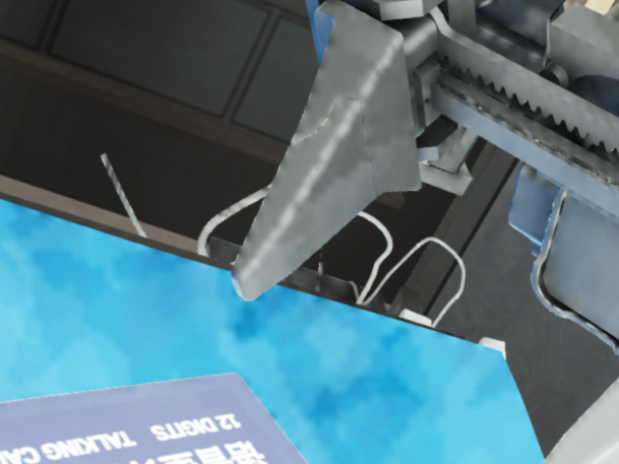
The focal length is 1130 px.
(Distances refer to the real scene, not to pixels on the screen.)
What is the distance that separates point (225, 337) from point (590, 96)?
27.6 cm

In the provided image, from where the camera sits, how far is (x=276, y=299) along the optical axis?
0.581 meters

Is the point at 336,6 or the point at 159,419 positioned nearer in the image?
the point at 159,419

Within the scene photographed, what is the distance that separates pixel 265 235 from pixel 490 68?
7.4cm

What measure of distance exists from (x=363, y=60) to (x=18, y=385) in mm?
224

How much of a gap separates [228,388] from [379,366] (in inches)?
13.11

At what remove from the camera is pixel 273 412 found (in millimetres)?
497

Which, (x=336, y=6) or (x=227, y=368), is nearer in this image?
(x=336, y=6)

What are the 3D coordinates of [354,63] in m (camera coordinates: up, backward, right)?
(0.043, -0.285, 0.011)

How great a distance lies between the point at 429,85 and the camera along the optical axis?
0.306m

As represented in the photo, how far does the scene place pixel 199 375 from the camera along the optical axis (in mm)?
496

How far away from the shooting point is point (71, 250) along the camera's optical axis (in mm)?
535

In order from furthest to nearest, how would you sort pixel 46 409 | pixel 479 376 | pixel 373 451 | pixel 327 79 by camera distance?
pixel 479 376 → pixel 373 451 → pixel 327 79 → pixel 46 409

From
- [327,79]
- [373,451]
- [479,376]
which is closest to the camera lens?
[327,79]

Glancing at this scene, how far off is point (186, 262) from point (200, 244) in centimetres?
57.2

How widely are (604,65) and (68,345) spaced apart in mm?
277

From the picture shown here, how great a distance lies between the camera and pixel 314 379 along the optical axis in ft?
1.750

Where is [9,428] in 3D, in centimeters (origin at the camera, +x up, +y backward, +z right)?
(-3.5, -20.4, -5.4)

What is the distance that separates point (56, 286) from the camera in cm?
50.5

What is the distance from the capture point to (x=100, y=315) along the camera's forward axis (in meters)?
0.501

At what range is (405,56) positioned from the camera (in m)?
0.295

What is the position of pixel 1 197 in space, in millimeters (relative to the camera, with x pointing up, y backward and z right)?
(17, -553, -149)

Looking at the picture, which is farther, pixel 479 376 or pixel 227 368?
pixel 479 376
